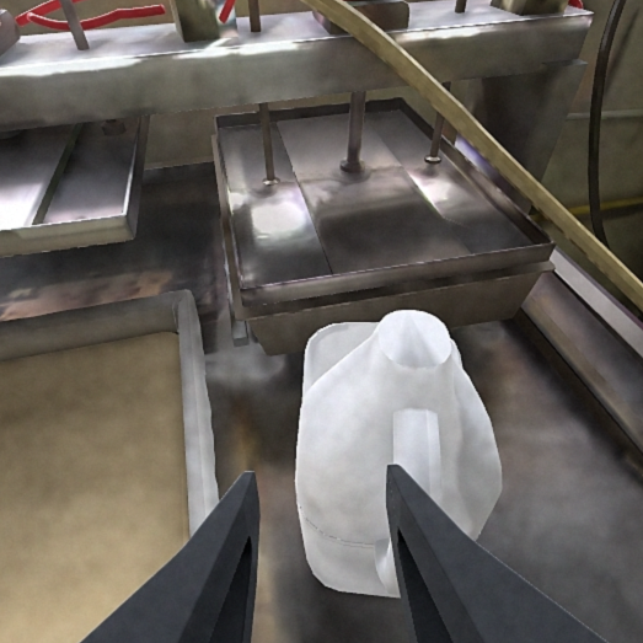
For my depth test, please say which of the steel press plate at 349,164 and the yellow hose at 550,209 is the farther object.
The steel press plate

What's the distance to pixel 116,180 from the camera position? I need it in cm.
42.8 cm

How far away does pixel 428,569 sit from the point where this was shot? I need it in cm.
7.0 cm

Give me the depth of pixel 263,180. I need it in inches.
23.5 in

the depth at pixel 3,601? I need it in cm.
27.0 cm

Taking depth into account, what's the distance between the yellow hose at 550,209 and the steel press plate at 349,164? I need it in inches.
10.7 in

